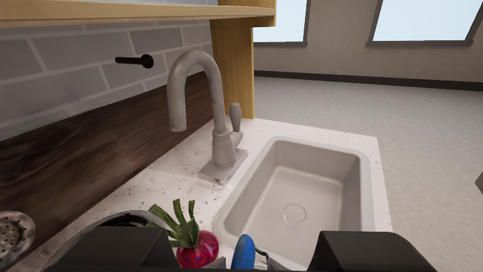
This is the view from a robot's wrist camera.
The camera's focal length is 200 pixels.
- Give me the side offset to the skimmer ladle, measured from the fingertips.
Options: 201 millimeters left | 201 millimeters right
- 201 millimeters left
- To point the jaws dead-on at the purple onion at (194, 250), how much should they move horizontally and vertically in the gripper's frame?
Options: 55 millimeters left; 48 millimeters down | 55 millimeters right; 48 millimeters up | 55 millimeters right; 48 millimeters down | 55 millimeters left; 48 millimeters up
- 55 millimeters left; 48 millimeters down
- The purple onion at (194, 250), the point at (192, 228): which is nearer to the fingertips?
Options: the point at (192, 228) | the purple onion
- the point at (192, 228)
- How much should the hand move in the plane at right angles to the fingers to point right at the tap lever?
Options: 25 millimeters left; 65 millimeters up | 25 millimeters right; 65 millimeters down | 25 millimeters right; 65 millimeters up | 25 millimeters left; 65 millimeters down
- 25 millimeters left; 65 millimeters up
